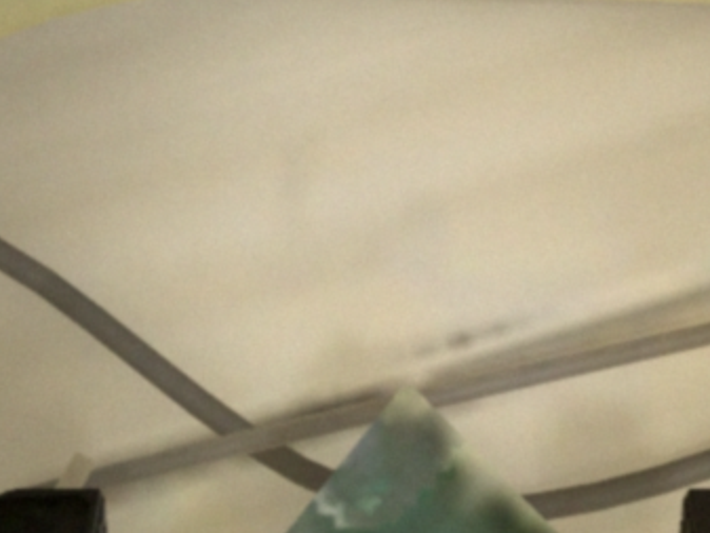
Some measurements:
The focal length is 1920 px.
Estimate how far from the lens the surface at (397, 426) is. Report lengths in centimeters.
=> 13.3 centimeters
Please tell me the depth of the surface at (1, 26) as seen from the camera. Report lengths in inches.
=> 4.8 inches
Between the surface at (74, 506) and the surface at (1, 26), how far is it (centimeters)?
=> 3.2 centimeters
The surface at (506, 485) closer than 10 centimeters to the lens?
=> no
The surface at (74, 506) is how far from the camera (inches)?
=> 5.0 inches
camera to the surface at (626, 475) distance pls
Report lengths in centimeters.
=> 15.8 centimeters
